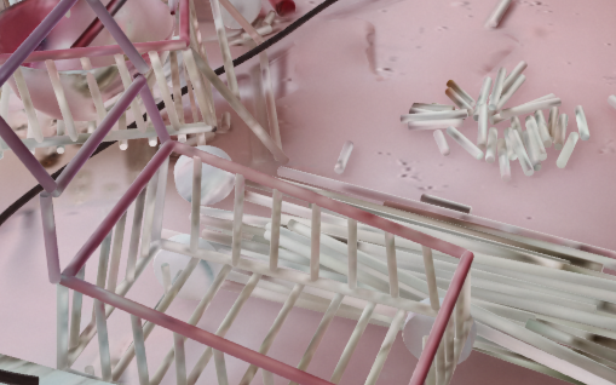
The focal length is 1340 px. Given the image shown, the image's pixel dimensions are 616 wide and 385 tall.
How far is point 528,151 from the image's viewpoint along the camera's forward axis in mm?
705

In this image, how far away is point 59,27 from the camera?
2.397 feet

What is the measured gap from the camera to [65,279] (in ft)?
1.599

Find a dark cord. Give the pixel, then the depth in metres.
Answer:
[17,379], 0.444 metres

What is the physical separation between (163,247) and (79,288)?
4.09 inches

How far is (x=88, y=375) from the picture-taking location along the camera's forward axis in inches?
20.22

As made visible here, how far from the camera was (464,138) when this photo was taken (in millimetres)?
716

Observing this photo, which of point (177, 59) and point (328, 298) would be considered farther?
point (177, 59)

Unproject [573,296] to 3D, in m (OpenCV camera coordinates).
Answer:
(0.117, 0.046, 0.593)

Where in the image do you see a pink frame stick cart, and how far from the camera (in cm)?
(201,276), 60.6 cm

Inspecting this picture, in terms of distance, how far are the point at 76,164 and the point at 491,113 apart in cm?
32.0

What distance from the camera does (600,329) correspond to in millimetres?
581

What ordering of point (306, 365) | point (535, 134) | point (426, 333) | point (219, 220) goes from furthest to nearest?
point (535, 134) > point (219, 220) > point (426, 333) > point (306, 365)

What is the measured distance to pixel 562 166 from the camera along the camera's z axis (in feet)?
2.283

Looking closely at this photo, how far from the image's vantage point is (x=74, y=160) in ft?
1.566

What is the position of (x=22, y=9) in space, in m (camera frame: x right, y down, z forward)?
(-0.152, -0.098, 0.717)

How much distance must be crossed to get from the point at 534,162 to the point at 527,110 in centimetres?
5.0

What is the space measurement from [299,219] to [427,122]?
0.117 metres

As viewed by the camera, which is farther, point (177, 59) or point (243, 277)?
point (177, 59)
